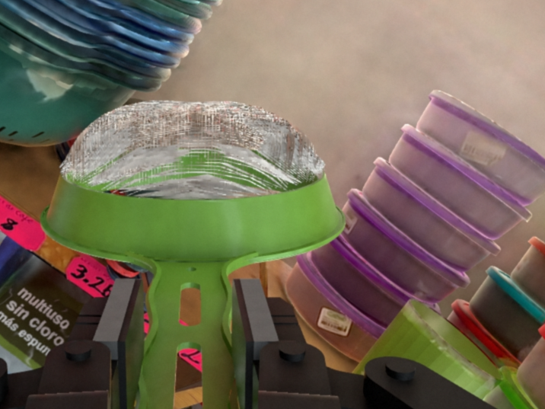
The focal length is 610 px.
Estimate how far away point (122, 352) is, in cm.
12.2
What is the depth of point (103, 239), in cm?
24.8
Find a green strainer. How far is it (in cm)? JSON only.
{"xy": [91, 224], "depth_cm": 25.3}
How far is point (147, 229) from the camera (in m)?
0.241
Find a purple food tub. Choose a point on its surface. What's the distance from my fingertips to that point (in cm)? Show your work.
Where the fingertips would meet: pixel (187, 324), depth ≈ 15.3 cm
Purple food tub: pixel (415, 213), depth ≈ 50.3 cm
Ahead = object depth - fingertip depth = 50.3 - 15.3 = 35.0 cm
Right of the fingertips ≈ 19.1 cm
Down from the fingertips ≈ -0.8 cm
Total distance = sqrt(ahead^2 + right^2 + down^2) = sqrt(35.0^2 + 19.1^2 + (-0.8)^2) = 39.9 cm
